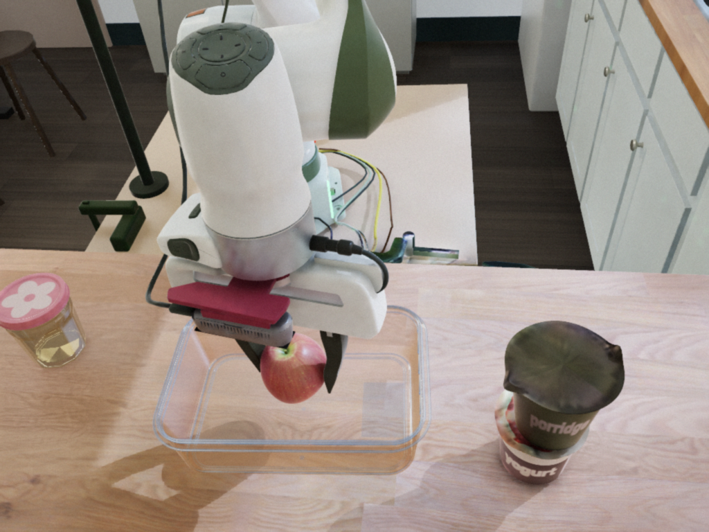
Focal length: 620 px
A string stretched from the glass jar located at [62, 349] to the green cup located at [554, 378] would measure 0.575 meters.
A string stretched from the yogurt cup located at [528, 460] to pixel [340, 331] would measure 0.220 meters.
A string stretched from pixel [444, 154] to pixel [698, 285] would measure 0.603 meters.
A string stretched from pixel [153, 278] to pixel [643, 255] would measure 1.277 meters.
